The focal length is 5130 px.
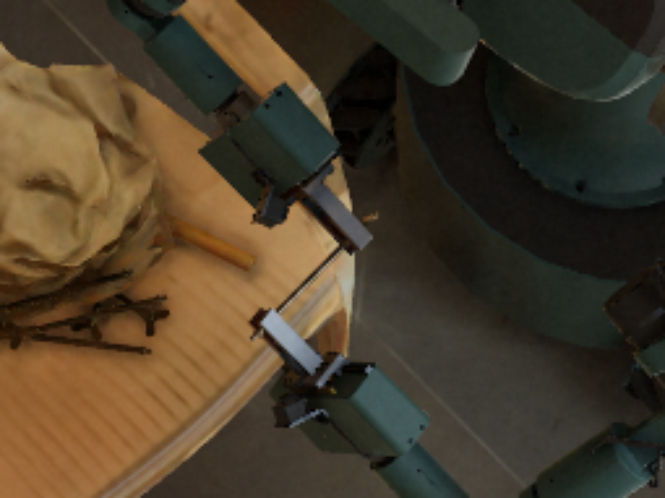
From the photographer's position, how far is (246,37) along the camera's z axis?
467.7cm

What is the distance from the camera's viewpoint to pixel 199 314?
15.775ft

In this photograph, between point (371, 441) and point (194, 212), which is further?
point (194, 212)

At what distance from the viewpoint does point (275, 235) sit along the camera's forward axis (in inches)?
189.85

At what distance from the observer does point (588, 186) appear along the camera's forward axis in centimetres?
498.7

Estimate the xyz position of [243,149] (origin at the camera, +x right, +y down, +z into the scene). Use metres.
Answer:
(-0.077, -0.086, 4.451)

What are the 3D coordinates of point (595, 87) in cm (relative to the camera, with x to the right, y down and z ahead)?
(21.0, -12.9, 409.0)

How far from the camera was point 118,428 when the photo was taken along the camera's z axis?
15.653ft

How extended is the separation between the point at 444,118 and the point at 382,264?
0.283 meters

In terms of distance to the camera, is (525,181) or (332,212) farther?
(525,181)

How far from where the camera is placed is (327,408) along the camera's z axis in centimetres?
444.0

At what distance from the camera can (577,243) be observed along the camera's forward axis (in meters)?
4.978

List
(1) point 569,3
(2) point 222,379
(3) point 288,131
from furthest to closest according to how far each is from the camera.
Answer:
(2) point 222,379 > (3) point 288,131 > (1) point 569,3

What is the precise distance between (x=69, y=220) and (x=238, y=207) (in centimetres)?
16.3

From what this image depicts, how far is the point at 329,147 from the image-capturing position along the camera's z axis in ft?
14.453

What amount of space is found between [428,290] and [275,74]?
62.9 cm

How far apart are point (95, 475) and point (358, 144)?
578mm
